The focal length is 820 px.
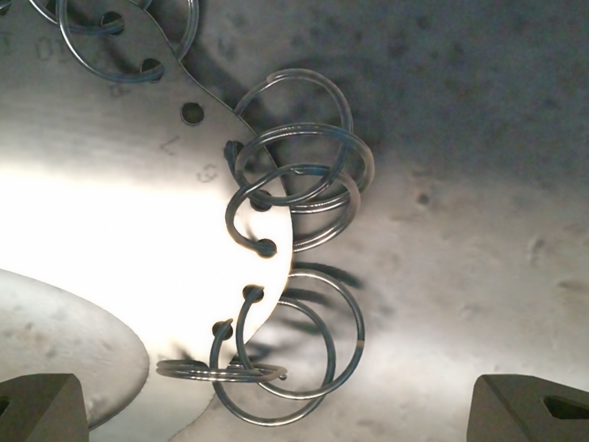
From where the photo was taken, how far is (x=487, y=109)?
13.7cm

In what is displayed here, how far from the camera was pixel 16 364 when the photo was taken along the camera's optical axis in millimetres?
160

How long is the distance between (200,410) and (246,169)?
4.9 centimetres

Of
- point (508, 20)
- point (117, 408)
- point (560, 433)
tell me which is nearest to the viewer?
point (560, 433)

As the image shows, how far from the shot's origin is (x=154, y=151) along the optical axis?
0.456 ft

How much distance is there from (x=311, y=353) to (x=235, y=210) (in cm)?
3.7

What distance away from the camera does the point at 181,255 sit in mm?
145

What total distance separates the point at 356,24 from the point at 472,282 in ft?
0.16

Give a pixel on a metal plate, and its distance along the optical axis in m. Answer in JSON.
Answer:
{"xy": [37, 92], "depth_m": 0.137}

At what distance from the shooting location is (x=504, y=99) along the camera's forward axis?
0.448 feet

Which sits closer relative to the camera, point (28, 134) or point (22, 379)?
point (22, 379)

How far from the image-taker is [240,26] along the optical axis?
0.14 meters

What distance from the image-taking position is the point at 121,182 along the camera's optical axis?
0.464 feet

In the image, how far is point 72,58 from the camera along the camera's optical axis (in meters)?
0.13

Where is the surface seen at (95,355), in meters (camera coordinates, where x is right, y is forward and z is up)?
(-0.038, 0.158, -0.026)

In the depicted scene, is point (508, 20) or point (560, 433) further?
point (508, 20)

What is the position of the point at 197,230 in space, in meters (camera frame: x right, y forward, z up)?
(-0.017, 0.143, -0.002)

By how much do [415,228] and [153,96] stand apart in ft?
0.17
